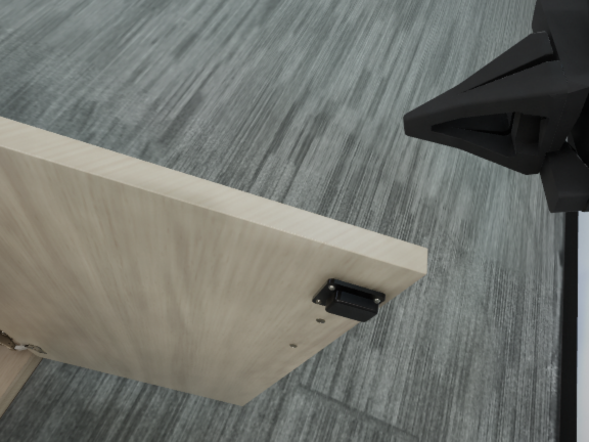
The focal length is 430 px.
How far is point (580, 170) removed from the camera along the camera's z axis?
22.0cm

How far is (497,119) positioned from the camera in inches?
10.00

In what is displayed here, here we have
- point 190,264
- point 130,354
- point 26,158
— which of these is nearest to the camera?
point 26,158

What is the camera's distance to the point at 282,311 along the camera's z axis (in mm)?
356

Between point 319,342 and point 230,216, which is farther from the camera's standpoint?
point 319,342

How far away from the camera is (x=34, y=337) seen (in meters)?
0.700

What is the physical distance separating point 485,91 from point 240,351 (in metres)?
0.398

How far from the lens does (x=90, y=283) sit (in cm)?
39.6

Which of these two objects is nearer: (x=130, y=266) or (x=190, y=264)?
(x=190, y=264)

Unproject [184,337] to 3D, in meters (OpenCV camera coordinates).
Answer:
(-0.128, 0.135, 0.500)

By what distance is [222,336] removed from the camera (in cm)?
46.2

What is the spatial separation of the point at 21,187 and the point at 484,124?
0.279 meters

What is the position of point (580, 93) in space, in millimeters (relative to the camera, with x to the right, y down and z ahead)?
(130, -58, 192)

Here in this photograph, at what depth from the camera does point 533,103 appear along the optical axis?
202 millimetres

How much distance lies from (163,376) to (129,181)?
651mm

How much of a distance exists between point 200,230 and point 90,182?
0.216 ft

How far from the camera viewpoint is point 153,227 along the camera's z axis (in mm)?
270
